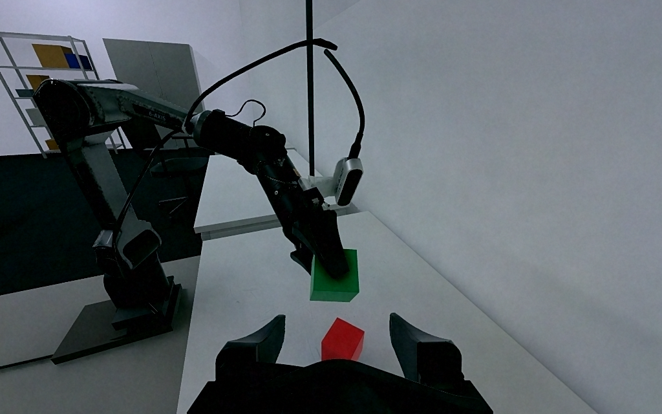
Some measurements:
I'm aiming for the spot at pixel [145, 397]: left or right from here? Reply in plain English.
I'd say left.
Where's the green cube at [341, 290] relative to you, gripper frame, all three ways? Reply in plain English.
Go 0.2 in right, 0.3 in up and 2.0 in forward.
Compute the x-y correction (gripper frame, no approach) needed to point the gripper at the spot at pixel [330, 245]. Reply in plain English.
I'd say 0.3 in left and 2.1 in up.
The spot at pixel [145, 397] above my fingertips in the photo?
No.
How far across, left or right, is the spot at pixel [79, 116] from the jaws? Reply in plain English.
I'd say 13.4 in left.
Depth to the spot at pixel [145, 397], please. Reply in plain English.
Looks like 15.7 in.
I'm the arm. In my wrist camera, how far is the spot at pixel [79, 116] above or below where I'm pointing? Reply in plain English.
That's 8.4 in up, gripper frame.
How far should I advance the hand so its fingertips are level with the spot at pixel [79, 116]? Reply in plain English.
The spot at pixel [79, 116]: 4.7 in.
